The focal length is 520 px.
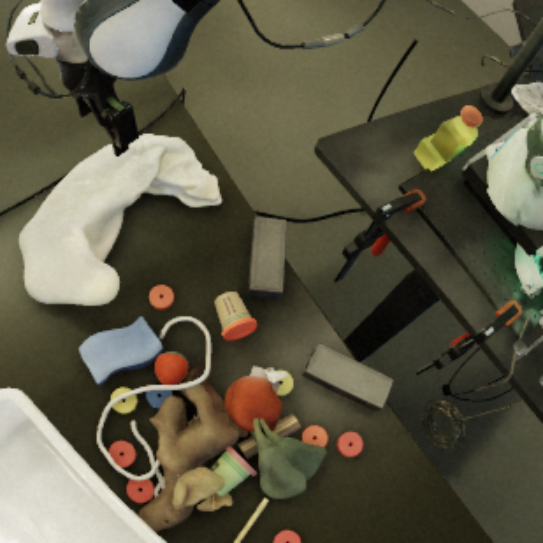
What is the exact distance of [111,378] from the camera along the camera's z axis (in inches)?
27.82

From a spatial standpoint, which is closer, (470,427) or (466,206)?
(466,206)

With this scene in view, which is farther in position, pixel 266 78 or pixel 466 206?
pixel 266 78

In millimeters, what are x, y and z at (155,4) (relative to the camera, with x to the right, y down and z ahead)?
(-92, -196, 344)

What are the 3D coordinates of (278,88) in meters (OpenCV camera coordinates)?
(0.018, -0.703, 1.904)

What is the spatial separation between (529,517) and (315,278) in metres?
1.054

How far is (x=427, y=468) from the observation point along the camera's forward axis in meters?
0.712

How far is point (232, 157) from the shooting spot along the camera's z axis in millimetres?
1750

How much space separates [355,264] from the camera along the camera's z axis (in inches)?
65.11

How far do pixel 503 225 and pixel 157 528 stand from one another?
0.671 m

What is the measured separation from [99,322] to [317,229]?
105.5 centimetres

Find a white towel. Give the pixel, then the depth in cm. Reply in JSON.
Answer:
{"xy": [90, 192], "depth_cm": 75.8}

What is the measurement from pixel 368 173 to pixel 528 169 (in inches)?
9.77

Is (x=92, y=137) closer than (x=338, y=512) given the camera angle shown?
No

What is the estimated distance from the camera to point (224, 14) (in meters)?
2.035

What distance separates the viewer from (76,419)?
0.677 meters

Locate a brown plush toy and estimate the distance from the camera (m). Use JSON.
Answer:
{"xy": [213, 431], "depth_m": 0.642}

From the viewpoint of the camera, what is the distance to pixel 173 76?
6.096ft

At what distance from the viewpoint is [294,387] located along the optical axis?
0.739m
